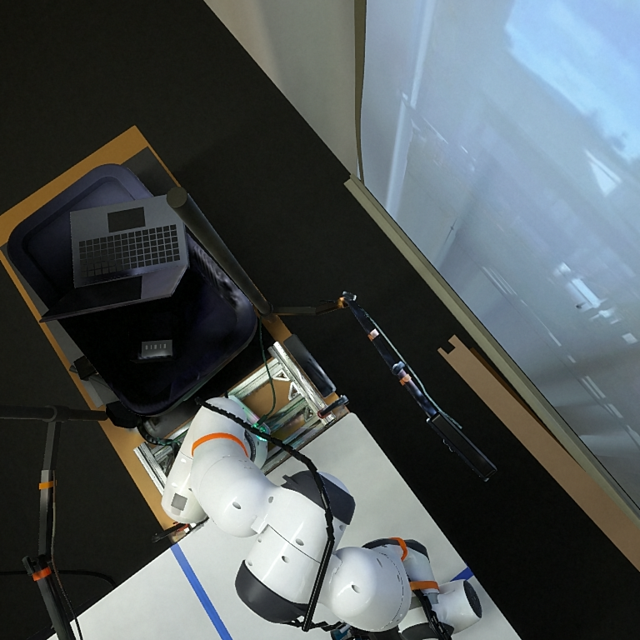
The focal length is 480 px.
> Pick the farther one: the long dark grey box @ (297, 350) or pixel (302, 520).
the long dark grey box @ (297, 350)
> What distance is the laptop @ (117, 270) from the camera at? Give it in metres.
approx. 1.26 m
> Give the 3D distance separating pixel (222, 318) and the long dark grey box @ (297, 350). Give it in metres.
approx. 0.24 m
